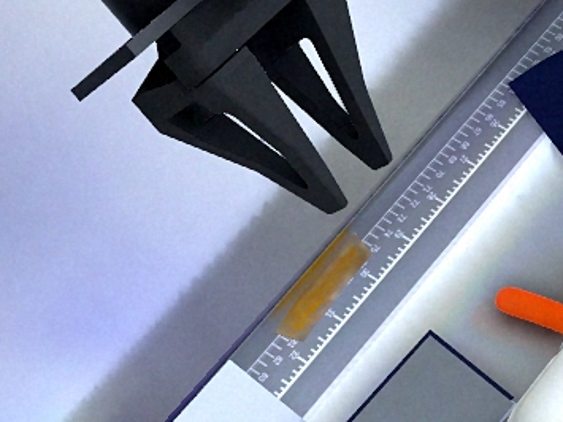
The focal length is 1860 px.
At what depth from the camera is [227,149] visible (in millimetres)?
716

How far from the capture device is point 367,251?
817 mm

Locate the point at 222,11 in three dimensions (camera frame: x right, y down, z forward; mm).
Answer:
(-21, -73, 679)

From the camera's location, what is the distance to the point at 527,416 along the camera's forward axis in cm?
50.3

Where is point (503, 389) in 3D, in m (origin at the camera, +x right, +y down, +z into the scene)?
(0.092, 0.074, 0.772)

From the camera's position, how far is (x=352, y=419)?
76.7cm

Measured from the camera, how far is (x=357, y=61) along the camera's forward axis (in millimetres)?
709

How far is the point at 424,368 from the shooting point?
779 mm

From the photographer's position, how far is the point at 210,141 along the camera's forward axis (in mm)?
717

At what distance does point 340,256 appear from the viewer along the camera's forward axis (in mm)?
817

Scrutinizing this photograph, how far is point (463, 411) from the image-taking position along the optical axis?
766 millimetres
